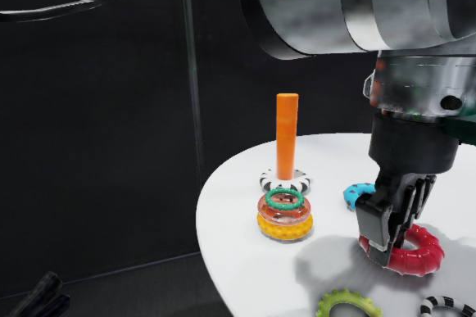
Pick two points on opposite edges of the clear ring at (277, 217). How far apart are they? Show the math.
Real size ≈ 8.0 cm
Edges: (257, 208), (311, 212)
Apparent size = √((311 − 257)² + (212 − 208)²) = 54 px
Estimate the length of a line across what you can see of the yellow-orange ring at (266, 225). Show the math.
Real size ≈ 8.1 cm
Edges: (258, 225), (312, 227)
Apparent size = √((312 − 258)² + (227 − 225)²) = 54 px
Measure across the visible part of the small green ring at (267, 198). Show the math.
Real size ≈ 5.9 cm
Edges: (264, 197), (303, 201)
Apparent size = √((303 − 264)² + (201 − 197)²) = 39 px
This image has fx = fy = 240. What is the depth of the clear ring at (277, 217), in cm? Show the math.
Distance = focal length × real size ÷ apparent size = 240 × 8.0 ÷ 54 = 35.6 cm
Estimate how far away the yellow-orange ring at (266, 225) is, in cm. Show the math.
Distance = focal length × real size ÷ apparent size = 240 × 8.1 ÷ 54 = 36.0 cm
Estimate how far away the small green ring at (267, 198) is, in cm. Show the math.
Distance = focal length × real size ÷ apparent size = 240 × 5.9 ÷ 39 = 36.3 cm
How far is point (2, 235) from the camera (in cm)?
137.0
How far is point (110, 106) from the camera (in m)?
1.338
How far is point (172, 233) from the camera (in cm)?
170.5
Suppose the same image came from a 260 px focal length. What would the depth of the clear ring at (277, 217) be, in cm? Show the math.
Distance = focal length × real size ÷ apparent size = 260 × 8.0 ÷ 54 = 38.5 cm
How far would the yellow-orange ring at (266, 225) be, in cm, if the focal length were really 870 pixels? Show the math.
Distance = focal length × real size ÷ apparent size = 870 × 8.1 ÷ 54 = 130.5 cm
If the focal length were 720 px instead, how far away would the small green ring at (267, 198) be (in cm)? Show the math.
Distance = focal length × real size ÷ apparent size = 720 × 5.9 ÷ 39 = 108.9 cm
